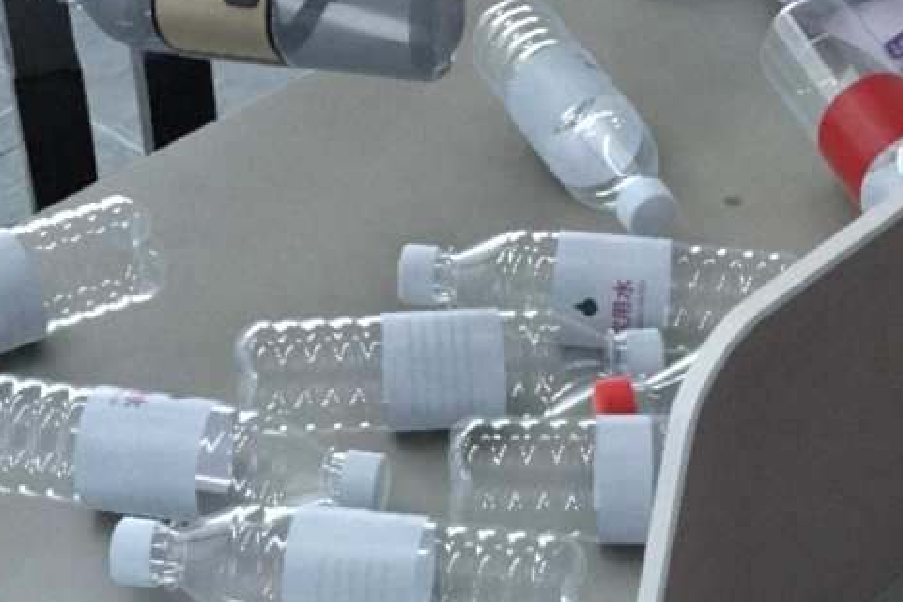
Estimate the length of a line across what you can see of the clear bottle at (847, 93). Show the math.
Actual span: about 6.6 cm
Edges: (801, 127), (895, 60)
Span in pixels = sqrt((895 - 801)^2 + (127 - 60)^2) = 115 px
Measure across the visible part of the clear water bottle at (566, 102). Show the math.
Actual span: about 5.9 cm
Edges: (525, 136), (605, 71)
Span in pixels = sqrt((605 - 525)^2 + (136 - 71)^2) = 103 px
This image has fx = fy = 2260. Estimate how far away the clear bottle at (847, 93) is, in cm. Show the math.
Distance = focal length * actual span / span in pixels = 2260 * 6.6 / 115 = 129.7 cm
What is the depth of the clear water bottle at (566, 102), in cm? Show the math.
Distance = focal length * actual span / span in pixels = 2260 * 5.9 / 103 = 129.5 cm
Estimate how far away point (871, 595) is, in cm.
87.2
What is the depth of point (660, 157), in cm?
133.6
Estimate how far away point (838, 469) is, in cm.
79.1
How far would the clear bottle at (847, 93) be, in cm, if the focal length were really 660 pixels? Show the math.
Distance = focal length * actual span / span in pixels = 660 * 6.6 / 115 = 37.9 cm
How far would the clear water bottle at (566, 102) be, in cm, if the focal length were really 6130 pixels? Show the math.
Distance = focal length * actual span / span in pixels = 6130 * 5.9 / 103 = 351.1 cm
